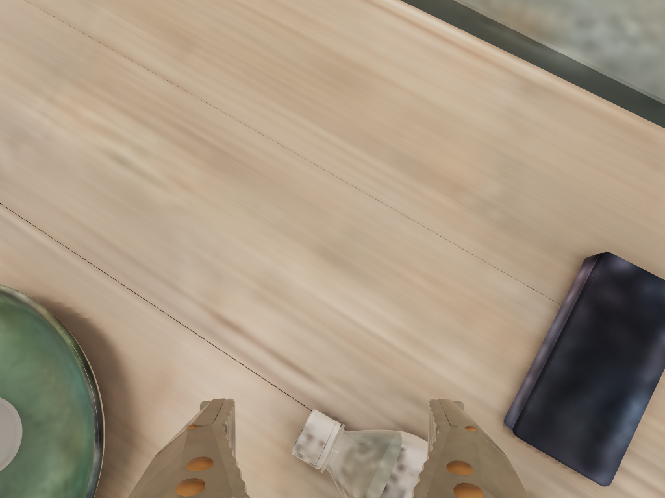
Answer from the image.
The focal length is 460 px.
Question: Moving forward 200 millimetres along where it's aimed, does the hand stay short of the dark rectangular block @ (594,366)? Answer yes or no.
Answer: no

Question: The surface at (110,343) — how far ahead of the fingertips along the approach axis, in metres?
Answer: 0.139

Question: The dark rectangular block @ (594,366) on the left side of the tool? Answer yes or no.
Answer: no

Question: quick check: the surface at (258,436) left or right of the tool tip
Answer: left

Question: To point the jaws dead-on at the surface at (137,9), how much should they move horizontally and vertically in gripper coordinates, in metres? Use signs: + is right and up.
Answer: -0.160, 0.259

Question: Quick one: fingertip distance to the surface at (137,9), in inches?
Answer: 14.4

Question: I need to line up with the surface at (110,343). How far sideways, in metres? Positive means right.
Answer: -0.160

